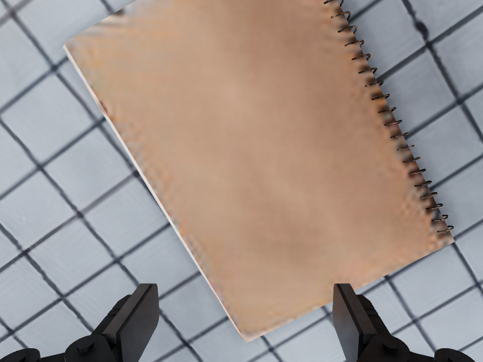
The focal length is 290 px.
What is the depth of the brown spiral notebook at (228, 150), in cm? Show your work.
True size ≈ 14.9 cm
Opposite edges: (149, 189), (375, 79)
Apparent size = √((375 − 149)² + (189 − 79)²) = 251 px
Distance = focal length × true size ÷ apparent size = 290 × 14.9 ÷ 251 = 17.2 cm
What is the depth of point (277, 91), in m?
0.169
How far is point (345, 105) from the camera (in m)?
0.171
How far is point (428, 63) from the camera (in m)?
0.179
